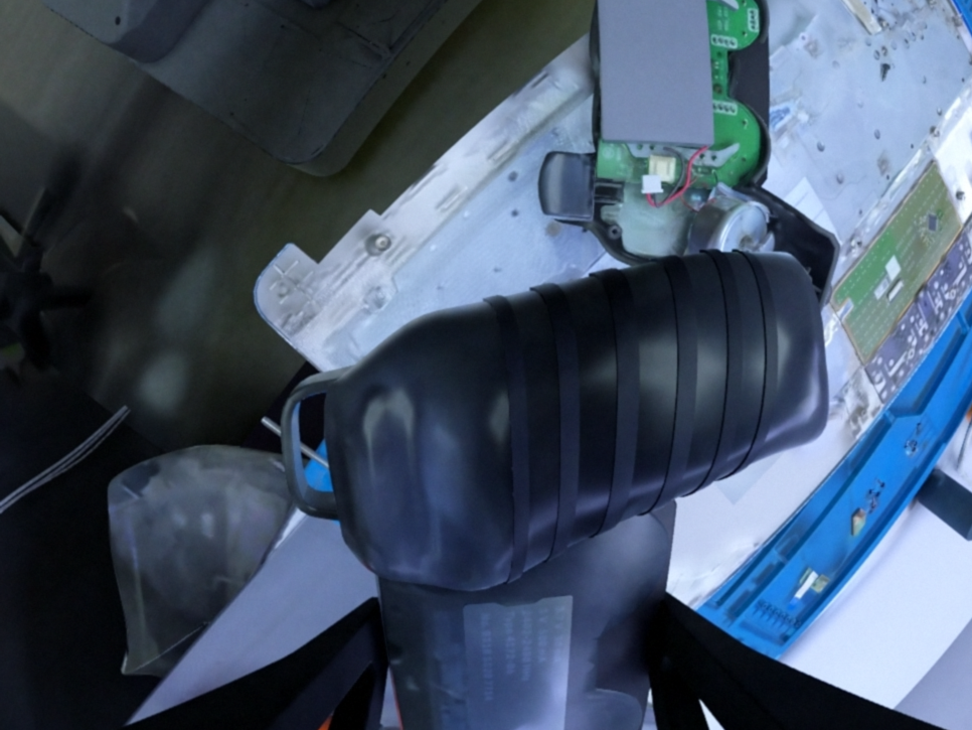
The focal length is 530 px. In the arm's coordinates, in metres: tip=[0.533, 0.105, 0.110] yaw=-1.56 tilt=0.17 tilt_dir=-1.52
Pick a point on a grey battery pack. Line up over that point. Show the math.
Grey battery pack: at (674, 33)
Spot straight below the gripper: (473, 444)
Offset right in the image ≈ 0.059 m
Offset up in the image ≈ 0.142 m
Image right, in the arm's axes = (cos(yaw), sin(yaw)) = (cos(-1.56), sin(-1.56)) = (0.011, -1.000)
Image up, in the arm's axes = (-sin(yaw), cos(yaw)) = (1.000, 0.011)
Move = offset right · image right + offset up · image up = 0.059 · (0.011, -1.000) + 0.142 · (1.000, 0.011) = (0.143, -0.057) m
Target = tip + move = (0.533, 0.105) + (0.143, -0.057) = (0.676, 0.048) m
Distance to move = √(0.143² + (-0.057)²) = 0.154 m
Lined up already (within 0.02 m)? 0.154 ≥ 0.02, so no
